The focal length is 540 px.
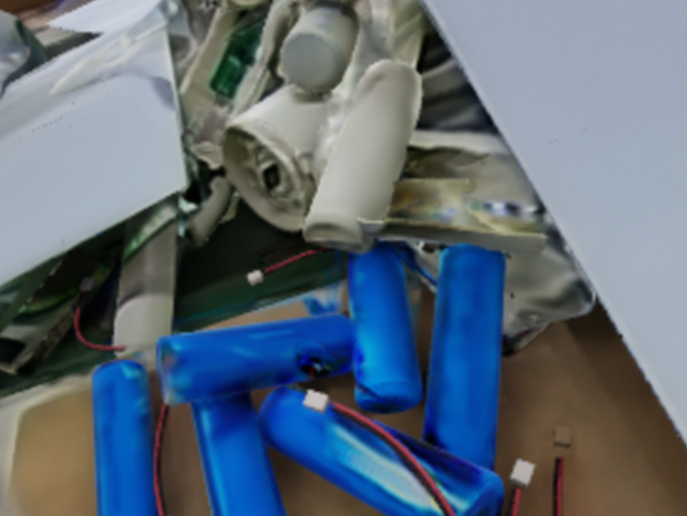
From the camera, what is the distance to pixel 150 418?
0.19m

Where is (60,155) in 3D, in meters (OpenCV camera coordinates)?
(-0.140, -0.048, 0.265)

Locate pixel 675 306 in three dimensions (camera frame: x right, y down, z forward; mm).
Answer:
(74, 12, 125)

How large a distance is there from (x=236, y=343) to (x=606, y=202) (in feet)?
0.37

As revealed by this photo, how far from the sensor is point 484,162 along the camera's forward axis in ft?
0.63

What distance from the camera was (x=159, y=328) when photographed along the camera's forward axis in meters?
0.23

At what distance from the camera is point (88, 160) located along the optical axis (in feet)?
0.83

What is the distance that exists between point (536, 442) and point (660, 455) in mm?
34

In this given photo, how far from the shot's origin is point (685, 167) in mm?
145

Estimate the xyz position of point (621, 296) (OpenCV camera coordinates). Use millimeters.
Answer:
(63, 10, 128)

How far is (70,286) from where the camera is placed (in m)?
0.29

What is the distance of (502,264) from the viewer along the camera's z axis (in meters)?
0.18

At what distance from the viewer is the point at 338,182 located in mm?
209

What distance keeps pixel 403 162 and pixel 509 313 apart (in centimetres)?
7.1

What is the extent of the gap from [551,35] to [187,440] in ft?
0.60

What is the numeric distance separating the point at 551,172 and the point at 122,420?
0.515ft

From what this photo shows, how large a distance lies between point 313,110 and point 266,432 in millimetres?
137

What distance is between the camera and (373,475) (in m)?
0.14
